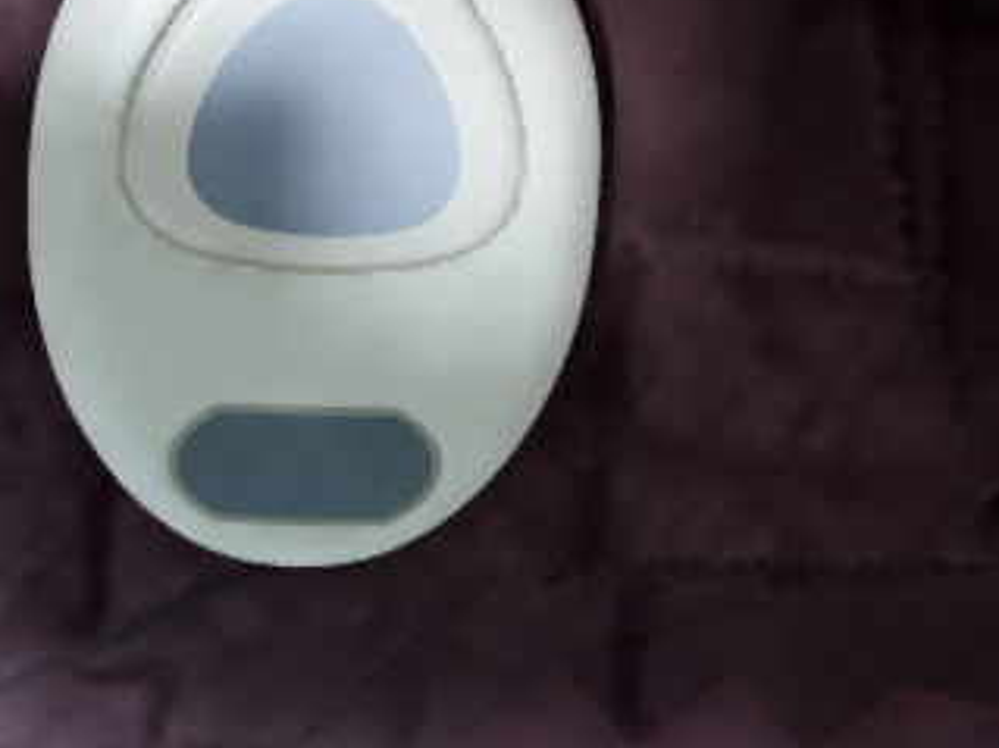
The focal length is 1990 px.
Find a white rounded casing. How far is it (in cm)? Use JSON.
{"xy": [277, 70], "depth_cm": 17.9}
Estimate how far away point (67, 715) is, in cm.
21.8
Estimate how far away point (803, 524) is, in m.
0.218
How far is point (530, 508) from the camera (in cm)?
21.5
